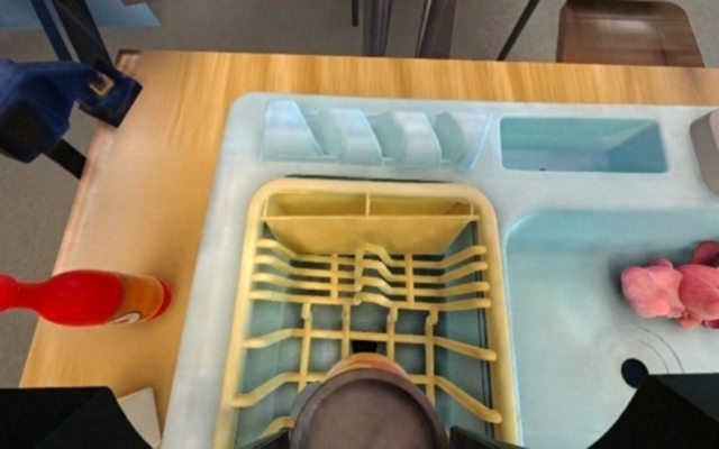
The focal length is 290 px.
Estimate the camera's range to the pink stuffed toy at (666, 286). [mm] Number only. 179
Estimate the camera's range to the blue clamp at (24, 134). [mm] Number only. 214
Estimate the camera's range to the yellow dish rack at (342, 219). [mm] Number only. 150
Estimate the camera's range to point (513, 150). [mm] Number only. 207
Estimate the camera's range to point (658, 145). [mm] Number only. 170
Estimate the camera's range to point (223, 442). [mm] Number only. 121
